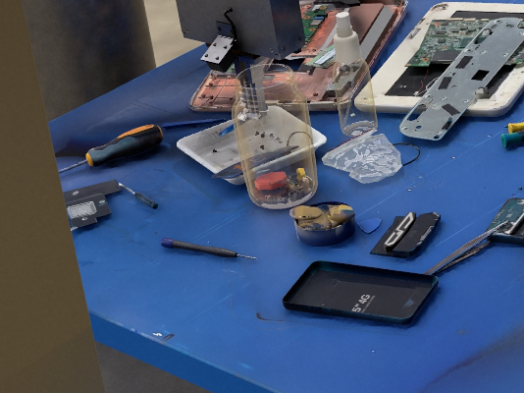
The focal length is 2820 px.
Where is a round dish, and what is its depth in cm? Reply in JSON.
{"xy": [318, 237], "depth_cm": 286.7}
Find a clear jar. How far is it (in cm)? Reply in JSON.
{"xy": [276, 140], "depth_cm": 291.1}
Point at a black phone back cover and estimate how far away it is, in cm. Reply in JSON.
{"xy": [354, 295], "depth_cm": 277.1}
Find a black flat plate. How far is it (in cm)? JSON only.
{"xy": [86, 208], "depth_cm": 301.3}
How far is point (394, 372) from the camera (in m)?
2.63
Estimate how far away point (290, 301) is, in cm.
277.8
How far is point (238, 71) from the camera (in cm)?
306.1
